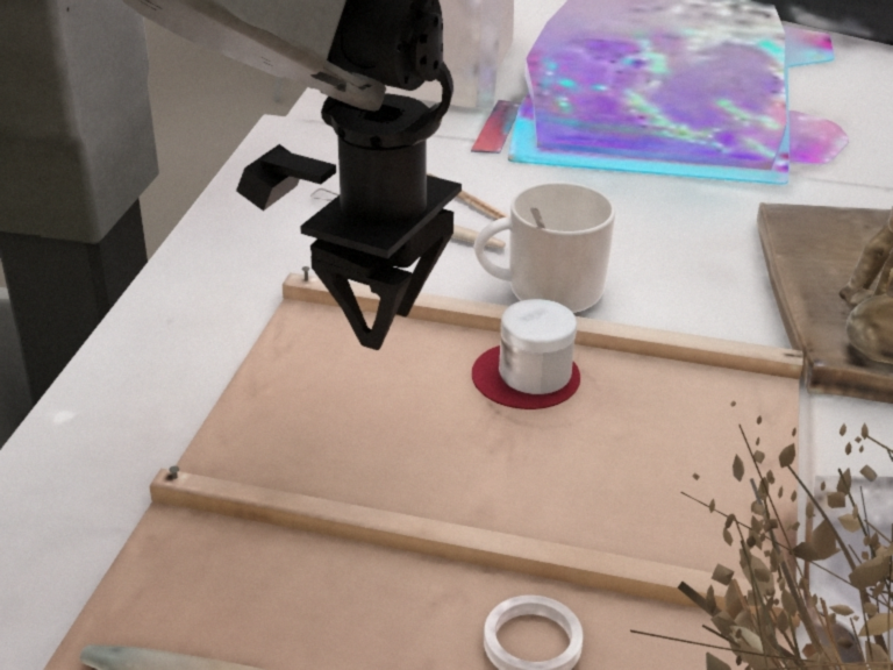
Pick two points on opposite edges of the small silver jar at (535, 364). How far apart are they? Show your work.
Physical size ≈ 5.8 cm
Endpoints: (500, 362), (571, 368)
Size in the image = √((571 − 500)² + (368 − 362)²) = 71 px
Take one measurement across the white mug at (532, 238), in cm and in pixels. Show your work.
Physical size ≈ 11.2 cm
Endpoints: (484, 227), (610, 256)
Size in the image = √((610 − 484)² + (256 − 227)²) = 129 px
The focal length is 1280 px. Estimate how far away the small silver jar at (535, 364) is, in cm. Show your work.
Depth = focal length × physical size ÷ size in the image = 1280 × 5.8 ÷ 71 = 104.6 cm
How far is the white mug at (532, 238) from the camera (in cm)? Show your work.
Depth = focal length × physical size ÷ size in the image = 1280 × 11.2 ÷ 129 = 111.1 cm
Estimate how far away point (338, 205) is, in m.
0.846
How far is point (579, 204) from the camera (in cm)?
115.4
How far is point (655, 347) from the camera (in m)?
1.071
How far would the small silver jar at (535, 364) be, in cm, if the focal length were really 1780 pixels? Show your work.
Depth = focal length × physical size ÷ size in the image = 1780 × 5.8 ÷ 71 = 145.4 cm
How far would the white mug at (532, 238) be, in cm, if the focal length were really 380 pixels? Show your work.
Depth = focal length × physical size ÷ size in the image = 380 × 11.2 ÷ 129 = 33.0 cm
